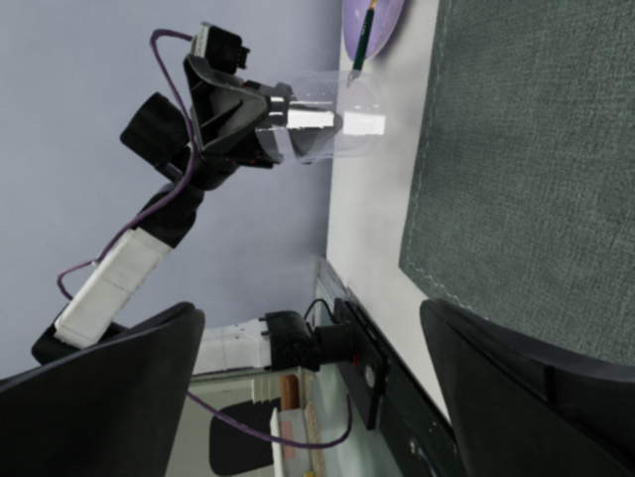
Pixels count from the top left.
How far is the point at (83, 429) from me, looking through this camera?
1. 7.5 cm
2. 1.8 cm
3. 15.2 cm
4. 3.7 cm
1
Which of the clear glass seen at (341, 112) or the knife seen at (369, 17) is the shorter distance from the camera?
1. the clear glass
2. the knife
1
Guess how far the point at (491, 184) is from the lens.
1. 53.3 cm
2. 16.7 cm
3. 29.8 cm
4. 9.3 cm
3
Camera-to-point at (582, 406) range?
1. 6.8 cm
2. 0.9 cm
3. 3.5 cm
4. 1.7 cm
1
